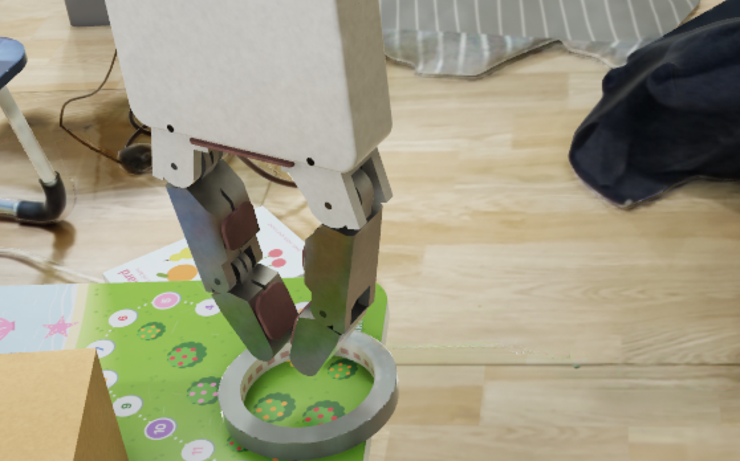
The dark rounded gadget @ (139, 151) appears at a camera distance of 171 centimeters.
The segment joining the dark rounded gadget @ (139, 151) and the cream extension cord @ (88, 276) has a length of 25 centimeters.
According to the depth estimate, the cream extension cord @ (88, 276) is 151 centimeters from the camera.
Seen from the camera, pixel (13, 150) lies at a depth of 180 centimeters.
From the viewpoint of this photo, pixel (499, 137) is 168 centimeters away.
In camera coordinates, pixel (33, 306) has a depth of 98 centimeters.
